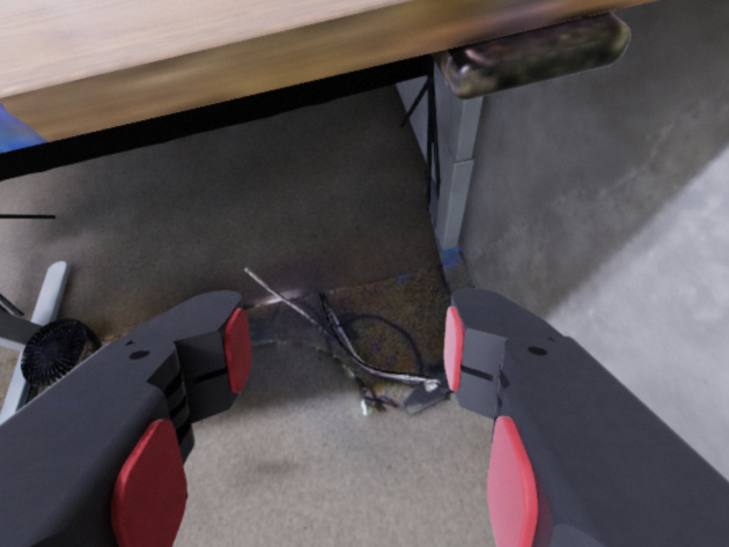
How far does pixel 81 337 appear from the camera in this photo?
1.04m

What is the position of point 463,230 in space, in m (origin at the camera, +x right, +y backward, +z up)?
(0.294, -0.981, 0.127)

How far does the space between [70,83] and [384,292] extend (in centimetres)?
93.0

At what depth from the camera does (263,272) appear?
114.3 cm

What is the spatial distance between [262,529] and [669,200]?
3.207 ft

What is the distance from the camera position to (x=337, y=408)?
892 mm

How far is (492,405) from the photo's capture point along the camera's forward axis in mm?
134

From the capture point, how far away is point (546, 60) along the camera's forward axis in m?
0.15

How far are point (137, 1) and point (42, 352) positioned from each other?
1240 mm

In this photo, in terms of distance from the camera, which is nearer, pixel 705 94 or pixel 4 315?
pixel 705 94

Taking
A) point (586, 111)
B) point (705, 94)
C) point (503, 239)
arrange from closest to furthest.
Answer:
1. point (705, 94)
2. point (586, 111)
3. point (503, 239)

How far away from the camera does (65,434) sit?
3.07 inches

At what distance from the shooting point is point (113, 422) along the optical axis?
81 mm

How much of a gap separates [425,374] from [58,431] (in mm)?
893

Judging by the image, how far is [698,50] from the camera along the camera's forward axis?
0.880ft

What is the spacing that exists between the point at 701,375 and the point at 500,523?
0.38 metres

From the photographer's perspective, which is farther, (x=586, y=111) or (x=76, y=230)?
(x=76, y=230)

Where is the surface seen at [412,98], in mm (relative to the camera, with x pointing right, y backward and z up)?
(185, -1270, 670)

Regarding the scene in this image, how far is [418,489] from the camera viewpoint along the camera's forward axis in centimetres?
77.9

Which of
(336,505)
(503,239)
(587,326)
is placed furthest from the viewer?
(336,505)

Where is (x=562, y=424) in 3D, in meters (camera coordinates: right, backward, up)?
(0.048, -0.079, -0.036)

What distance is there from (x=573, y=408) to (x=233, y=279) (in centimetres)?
117.5

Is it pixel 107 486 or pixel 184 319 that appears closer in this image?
pixel 107 486
